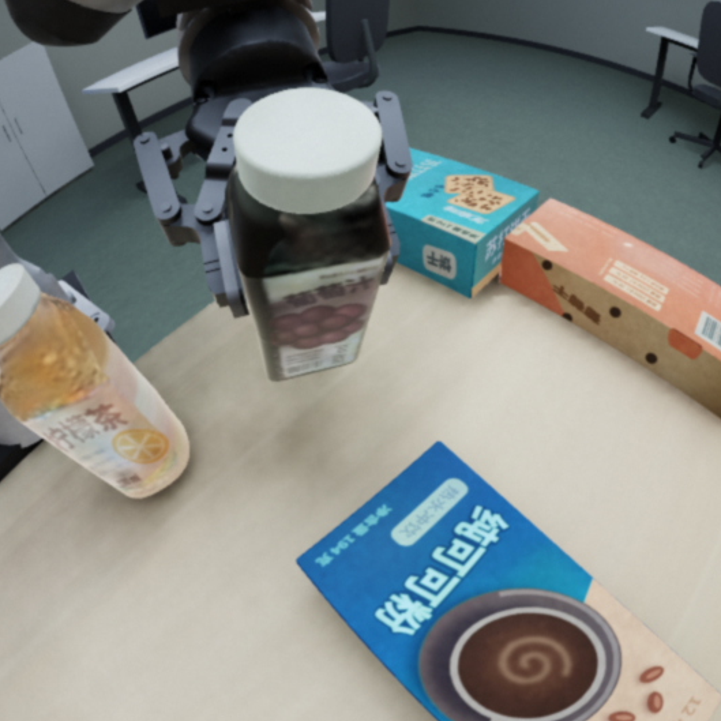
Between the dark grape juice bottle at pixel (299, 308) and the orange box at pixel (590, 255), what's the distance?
245 mm
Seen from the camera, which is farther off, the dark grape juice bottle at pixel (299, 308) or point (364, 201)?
the dark grape juice bottle at pixel (299, 308)
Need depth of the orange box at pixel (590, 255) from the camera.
295 mm
